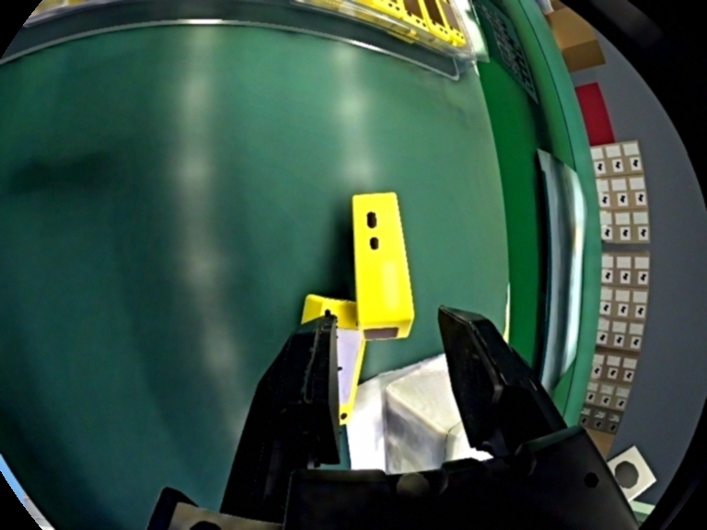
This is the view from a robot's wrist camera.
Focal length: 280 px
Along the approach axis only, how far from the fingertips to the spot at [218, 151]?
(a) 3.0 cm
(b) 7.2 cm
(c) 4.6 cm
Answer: (a)
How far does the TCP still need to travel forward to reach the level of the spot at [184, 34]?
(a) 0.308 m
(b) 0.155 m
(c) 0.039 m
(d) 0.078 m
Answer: (c)
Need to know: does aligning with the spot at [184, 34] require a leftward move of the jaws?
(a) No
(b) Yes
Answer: (b)
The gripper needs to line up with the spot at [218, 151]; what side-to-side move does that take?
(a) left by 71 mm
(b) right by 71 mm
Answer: (a)
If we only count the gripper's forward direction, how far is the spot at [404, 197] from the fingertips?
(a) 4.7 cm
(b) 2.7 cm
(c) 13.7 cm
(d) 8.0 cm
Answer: (d)
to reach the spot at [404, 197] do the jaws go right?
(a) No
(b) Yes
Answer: (b)
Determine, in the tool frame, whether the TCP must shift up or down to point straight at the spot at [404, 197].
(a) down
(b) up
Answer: (b)
